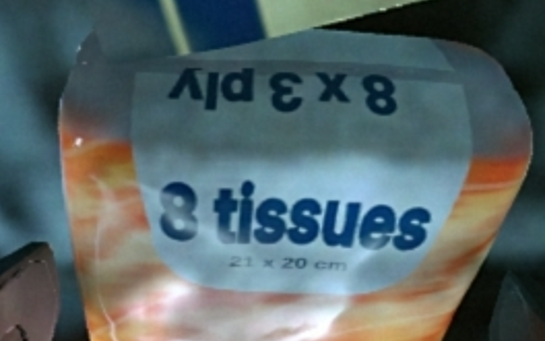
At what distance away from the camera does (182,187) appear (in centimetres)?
6.2

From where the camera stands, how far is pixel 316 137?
60 millimetres

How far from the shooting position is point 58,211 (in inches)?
4.36

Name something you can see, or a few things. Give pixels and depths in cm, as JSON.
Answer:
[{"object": "small orange tissue pack", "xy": [331, 226], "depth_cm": 6.6}]

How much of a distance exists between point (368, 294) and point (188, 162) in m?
0.030

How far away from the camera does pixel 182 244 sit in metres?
0.068

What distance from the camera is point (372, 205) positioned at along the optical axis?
0.064 meters

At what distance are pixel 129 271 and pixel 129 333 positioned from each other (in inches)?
0.49

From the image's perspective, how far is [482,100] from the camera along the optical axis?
65mm

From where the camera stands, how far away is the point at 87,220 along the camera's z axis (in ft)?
0.220

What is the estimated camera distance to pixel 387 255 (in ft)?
0.227

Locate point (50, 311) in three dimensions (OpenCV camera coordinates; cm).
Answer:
(-3.4, 2.1, 9.5)

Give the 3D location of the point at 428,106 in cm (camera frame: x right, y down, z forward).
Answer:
(1.7, -0.7, 6.3)
